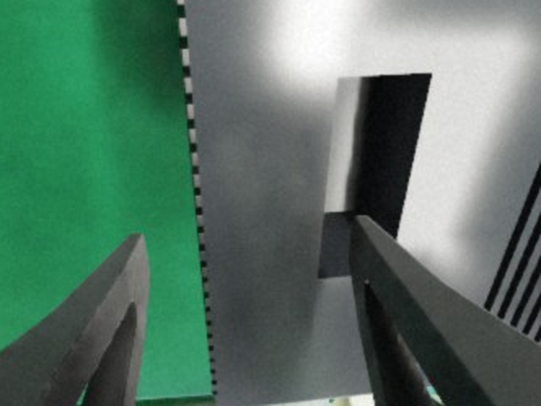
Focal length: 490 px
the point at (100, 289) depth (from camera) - 9 cm
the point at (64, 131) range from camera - 29 cm
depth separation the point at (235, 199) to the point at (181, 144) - 19 cm
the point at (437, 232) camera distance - 13 cm
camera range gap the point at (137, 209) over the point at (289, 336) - 18 cm
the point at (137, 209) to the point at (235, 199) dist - 24 cm
